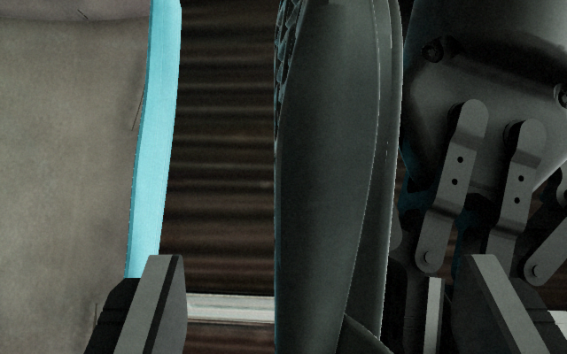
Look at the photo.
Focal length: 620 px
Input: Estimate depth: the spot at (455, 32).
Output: That's 237 mm.
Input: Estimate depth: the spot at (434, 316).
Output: That's 236 mm.
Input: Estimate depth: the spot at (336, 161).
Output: That's 159 mm.
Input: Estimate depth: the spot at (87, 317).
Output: That's 372 mm.
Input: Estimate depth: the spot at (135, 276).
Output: That's 307 mm.
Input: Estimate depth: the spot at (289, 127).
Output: That's 155 mm.
